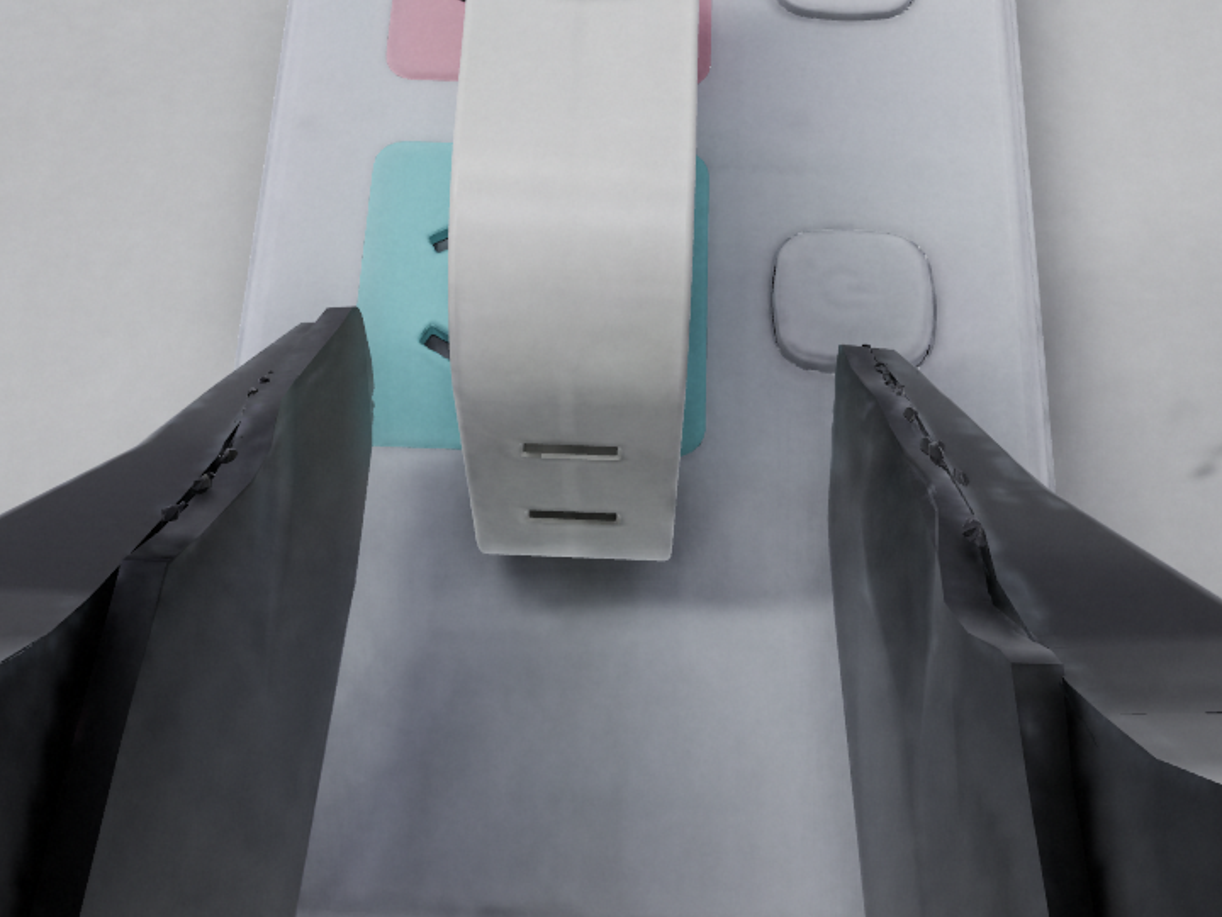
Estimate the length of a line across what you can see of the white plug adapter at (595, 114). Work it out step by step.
Physical size: about 1.6 cm
Edges: (456, 110), (695, 118)
Apparent size = sqrt((695 - 456)^2 + (118 - 110)^2) = 239 px
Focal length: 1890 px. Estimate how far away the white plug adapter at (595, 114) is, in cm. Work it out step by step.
Distance = focal length * physical size / apparent size = 1890 * 1.6 / 239 = 12.7 cm
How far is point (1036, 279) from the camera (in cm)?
18.8
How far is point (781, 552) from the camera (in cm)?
17.2
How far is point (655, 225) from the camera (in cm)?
12.5
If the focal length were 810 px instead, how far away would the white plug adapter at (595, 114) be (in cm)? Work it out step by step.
Distance = focal length * physical size / apparent size = 810 * 1.6 / 239 = 5.4 cm
